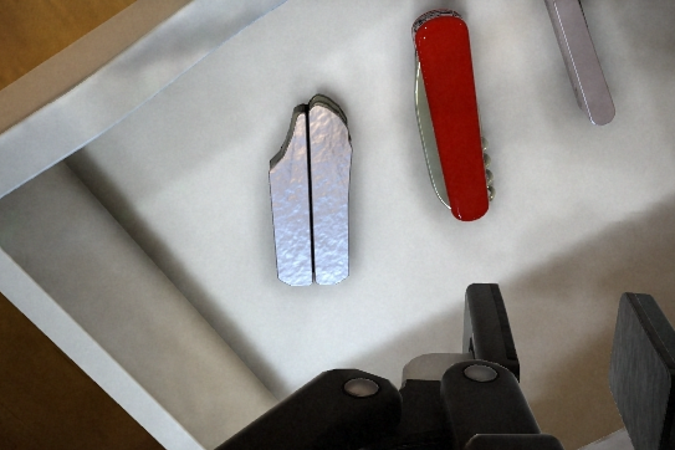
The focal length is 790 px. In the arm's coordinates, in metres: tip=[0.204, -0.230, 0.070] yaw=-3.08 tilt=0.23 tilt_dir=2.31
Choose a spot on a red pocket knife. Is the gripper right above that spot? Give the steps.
Red pocket knife: pixel (446, 156)
Spot straight below the gripper: (434, 76)
Gap right in the image: about 0.007 m
Gap up in the image: about -0.033 m
Image right, in the arm's axes = (cos(yaw), sin(yaw)) = (cos(-3.08), sin(-3.08)) = (-0.998, -0.062)
Image up, in the arm's axes = (-sin(yaw), cos(yaw)) = (0.062, -0.998)
Move = gap right * image right + gap up * image up = 0.007 * (-0.998, -0.062) + (-0.033) * (0.062, -0.998) = (-0.009, 0.033) m
New position = tip + move = (0.204, -0.230) + (-0.009, 0.033) = (0.195, -0.197) m
Distance to move = sqrt((-0.009)^2 + 0.033^2) = 0.034 m
Lined up (within 0.02 m)? 0.034 >= 0.02, so no
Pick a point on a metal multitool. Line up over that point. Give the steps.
Metal multitool: pixel (307, 209)
Spot straight below the gripper: (434, 76)
Gap right in the image: about -0.051 m
Gap up in the image: about -0.059 m
Image right, in the arm's axes = (cos(yaw), sin(yaw)) = (cos(-3.08), sin(-3.08)) = (-0.998, -0.062)
Image up, in the arm's axes = (-sin(yaw), cos(yaw)) = (0.062, -0.998)
Move = gap right * image right + gap up * image up = -0.051 * (-0.998, -0.062) + (-0.059) * (0.062, -0.998) = (0.047, 0.062) m
New position = tip + move = (0.204, -0.230) + (0.047, 0.062) = (0.251, -0.168) m
Distance to move = sqrt(0.047^2 + 0.062^2) = 0.078 m
Lined up to begin with (within 0.02 m)? 0.078 >= 0.02, so no
